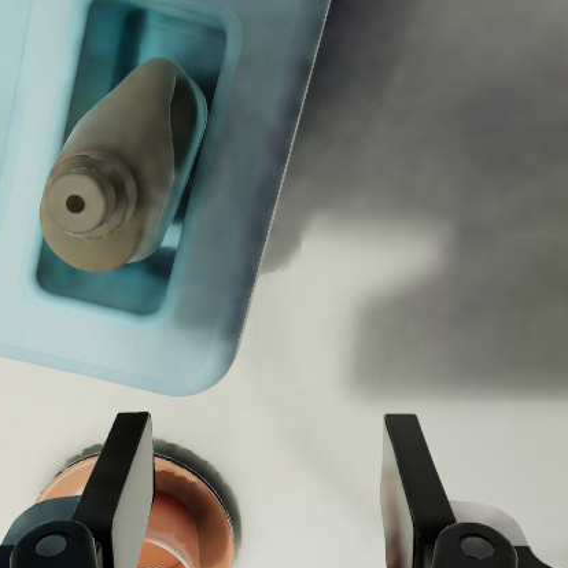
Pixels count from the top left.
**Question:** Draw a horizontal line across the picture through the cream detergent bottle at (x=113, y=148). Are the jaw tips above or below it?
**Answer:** The jaw tips appear below the cream detergent bottle at (x=113, y=148) in the picture.

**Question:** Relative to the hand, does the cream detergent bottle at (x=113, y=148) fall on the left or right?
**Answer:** Pretty sure it's left.

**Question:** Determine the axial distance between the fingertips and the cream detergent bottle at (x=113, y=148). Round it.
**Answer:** Around 0.02 metres to go.

